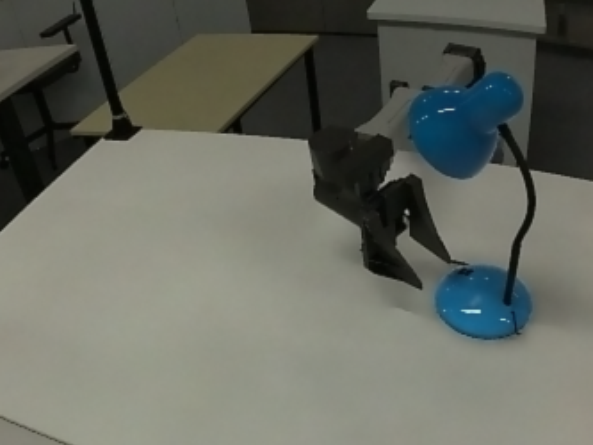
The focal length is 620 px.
farther item, the spot at pixel (376,120) vs the blue lamp at (481,296) = spot at pixel (376,120)
distant one of the spot at pixel (32,292), the spot at pixel (40,214) = spot at pixel (40,214)
deeper of the spot at pixel (367,244) and the spot at pixel (29,253) = spot at pixel (29,253)
depth to the spot at pixel (93,429) (mm) = 731
depth to the spot at pixel (471,169) (mm) = 697
